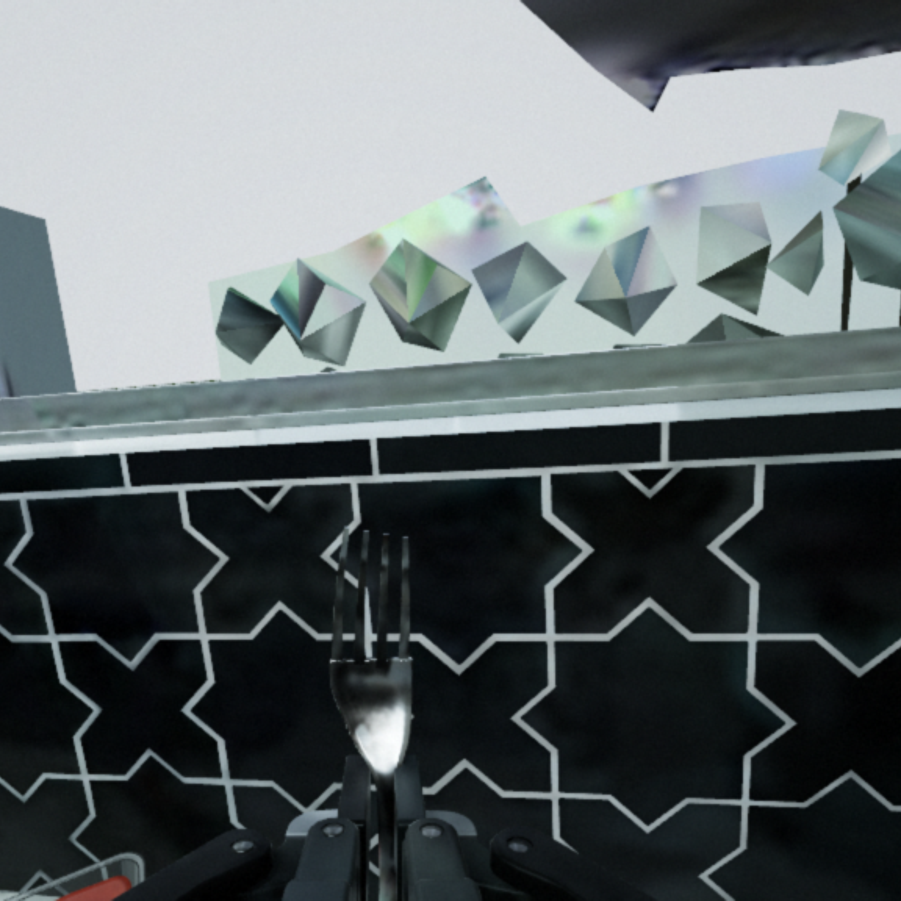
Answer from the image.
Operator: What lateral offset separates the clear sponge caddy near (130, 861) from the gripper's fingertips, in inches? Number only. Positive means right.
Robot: -6.6
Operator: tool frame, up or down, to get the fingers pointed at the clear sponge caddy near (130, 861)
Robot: down
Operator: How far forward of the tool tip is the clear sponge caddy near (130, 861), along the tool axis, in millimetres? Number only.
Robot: 219
